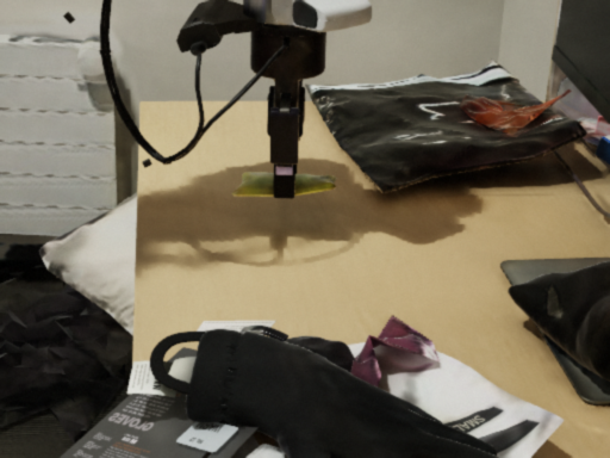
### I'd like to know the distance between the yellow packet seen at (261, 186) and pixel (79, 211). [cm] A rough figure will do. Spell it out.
one hundred fifty centimetres

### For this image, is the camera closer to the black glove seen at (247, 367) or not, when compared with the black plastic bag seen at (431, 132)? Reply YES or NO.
YES

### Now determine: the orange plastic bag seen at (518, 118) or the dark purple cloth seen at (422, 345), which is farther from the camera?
the orange plastic bag

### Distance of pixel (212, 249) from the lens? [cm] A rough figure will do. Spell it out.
one hundred fourteen centimetres

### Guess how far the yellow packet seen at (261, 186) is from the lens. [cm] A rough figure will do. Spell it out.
one hundred nineteen centimetres

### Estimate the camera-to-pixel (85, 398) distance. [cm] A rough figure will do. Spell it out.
two hundred twenty-seven centimetres

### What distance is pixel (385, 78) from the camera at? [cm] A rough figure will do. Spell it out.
two hundred sixty-six centimetres

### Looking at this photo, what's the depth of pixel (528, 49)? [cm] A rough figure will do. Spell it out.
two hundred forty-six centimetres

